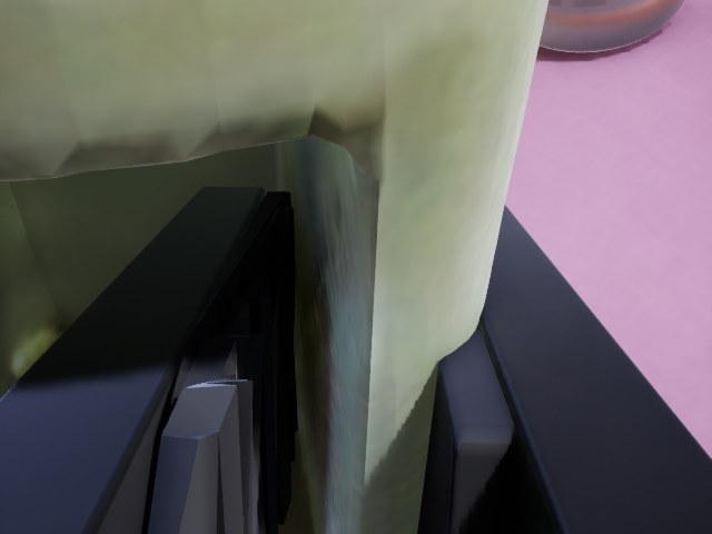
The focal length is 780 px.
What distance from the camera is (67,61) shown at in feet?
0.084

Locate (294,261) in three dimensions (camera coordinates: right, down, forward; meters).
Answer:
(-0.006, -0.001, 0.078)

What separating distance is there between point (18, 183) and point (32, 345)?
0.089 feet

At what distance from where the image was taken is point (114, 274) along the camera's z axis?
0.119m

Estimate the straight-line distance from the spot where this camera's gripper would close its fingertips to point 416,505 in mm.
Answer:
33

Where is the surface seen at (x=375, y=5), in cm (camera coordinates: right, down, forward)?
(0.1, -1.0, 2.9)

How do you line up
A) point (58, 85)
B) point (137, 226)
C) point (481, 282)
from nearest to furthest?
point (58, 85) < point (481, 282) < point (137, 226)

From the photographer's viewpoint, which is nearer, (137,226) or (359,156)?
(359,156)

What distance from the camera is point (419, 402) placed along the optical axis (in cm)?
4.6

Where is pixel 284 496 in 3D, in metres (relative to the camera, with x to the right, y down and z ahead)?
(-0.007, 0.022, 0.073)

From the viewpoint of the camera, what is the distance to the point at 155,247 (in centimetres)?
6.1

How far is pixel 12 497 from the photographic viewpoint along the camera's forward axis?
31mm

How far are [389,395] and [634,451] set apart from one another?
0.014 meters

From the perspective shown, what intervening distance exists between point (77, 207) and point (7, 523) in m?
0.086

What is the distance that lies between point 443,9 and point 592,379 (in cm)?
2.1

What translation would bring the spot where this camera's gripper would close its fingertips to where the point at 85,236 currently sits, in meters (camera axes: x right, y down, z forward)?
(-0.038, -0.010, 0.029)

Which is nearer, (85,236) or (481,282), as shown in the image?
(481,282)

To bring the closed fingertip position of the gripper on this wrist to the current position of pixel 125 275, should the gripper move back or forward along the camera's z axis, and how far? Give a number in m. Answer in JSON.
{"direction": "back", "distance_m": 0.030}

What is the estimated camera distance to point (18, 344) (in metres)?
0.116

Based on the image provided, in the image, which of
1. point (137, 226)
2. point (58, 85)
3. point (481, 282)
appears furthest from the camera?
point (137, 226)

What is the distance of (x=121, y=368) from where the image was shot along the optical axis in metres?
0.041

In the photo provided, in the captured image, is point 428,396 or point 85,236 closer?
point 428,396

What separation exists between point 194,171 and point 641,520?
0.084 meters

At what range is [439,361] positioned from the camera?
0.045 meters

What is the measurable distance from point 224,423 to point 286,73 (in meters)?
0.019

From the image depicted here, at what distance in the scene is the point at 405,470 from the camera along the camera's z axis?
0.164 ft
